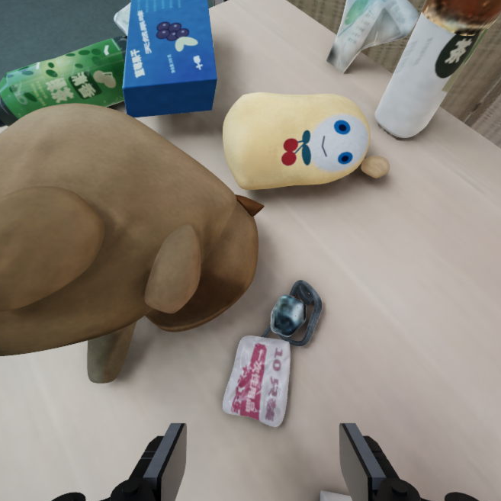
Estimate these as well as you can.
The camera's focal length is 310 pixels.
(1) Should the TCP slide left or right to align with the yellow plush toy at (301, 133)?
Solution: I'm going with right.
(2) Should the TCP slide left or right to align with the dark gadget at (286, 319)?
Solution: I'm going with right.
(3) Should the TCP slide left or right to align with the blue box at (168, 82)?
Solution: I'm going with left.
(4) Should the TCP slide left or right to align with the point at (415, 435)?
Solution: I'm going with right.
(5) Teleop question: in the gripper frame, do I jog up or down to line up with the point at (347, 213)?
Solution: It's up in the gripper's frame.
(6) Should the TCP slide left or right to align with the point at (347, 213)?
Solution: I'm going with right.
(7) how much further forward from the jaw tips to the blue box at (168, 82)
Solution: The blue box at (168, 82) is 139 millimetres ahead.
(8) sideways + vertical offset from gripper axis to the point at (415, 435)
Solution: It's 125 millimetres right and 60 millimetres down.
